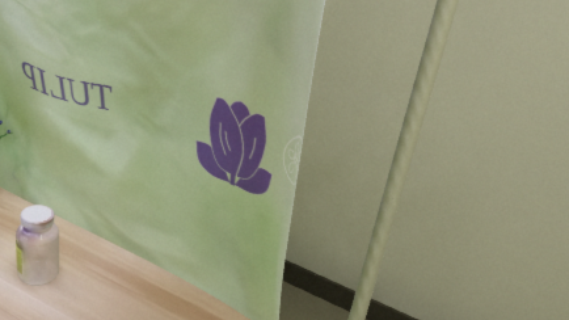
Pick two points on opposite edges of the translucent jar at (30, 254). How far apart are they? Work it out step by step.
True size: about 6.4 cm
Edge pixels: (15, 254), (58, 254)
Size in pixels = 58 - 15 = 43 px
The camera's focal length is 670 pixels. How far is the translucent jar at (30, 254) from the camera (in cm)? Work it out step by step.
Distance from the camera = focal length * true size / size in pixels = 670 * 6.4 / 43 = 99.7 cm
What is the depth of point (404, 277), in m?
2.043
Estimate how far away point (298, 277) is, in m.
2.247
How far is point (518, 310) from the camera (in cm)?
188.5
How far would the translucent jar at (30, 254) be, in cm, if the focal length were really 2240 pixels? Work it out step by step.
Distance from the camera = focal length * true size / size in pixels = 2240 * 6.4 / 43 = 333.4 cm
